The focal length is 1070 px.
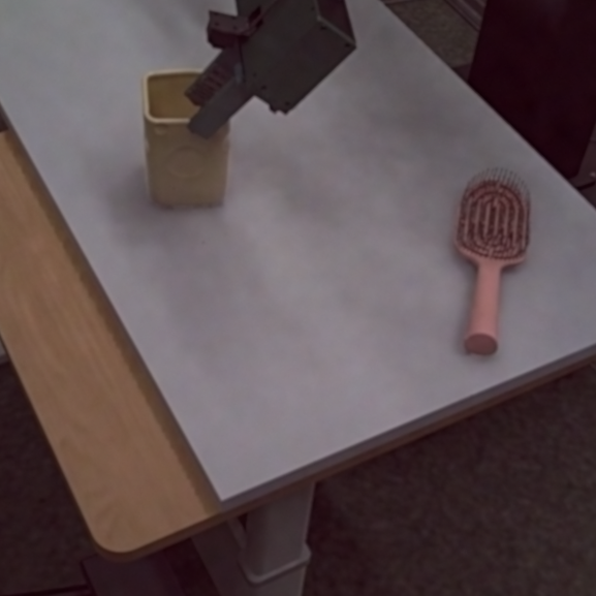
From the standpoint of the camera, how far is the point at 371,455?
92.0cm

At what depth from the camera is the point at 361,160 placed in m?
1.134

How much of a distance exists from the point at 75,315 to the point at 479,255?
0.384 meters

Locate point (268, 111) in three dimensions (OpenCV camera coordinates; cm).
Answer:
(-3.3, -20.7, 117.9)

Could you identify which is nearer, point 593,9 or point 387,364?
point 387,364

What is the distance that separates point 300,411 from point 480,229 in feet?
0.886

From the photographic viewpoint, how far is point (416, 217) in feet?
3.545

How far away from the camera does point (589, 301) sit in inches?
40.16

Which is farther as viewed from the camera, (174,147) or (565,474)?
(565,474)

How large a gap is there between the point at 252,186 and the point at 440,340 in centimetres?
26.3

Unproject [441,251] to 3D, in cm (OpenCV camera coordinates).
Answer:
(14.1, -4.6, 105.0)

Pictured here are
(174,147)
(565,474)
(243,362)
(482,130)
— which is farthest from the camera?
(565,474)

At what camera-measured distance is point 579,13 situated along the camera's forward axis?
4.143 feet

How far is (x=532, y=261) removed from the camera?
1.050m

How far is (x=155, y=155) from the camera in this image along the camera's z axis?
1.006 meters

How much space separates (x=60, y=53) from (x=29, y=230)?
274 millimetres

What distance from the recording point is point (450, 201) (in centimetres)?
110.1
